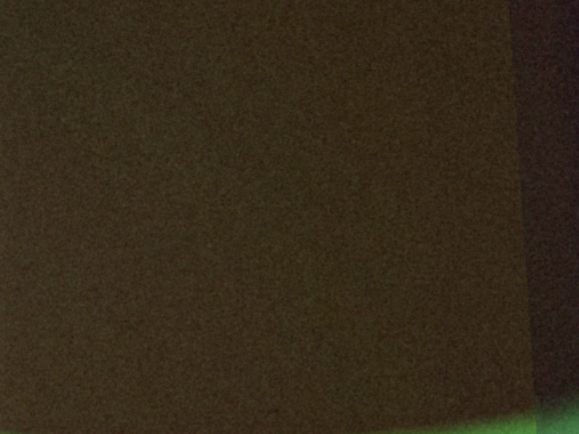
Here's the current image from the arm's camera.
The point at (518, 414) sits 5.0 cm from the camera.
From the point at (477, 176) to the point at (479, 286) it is 0.7 cm.
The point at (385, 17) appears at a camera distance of 4.8 cm.
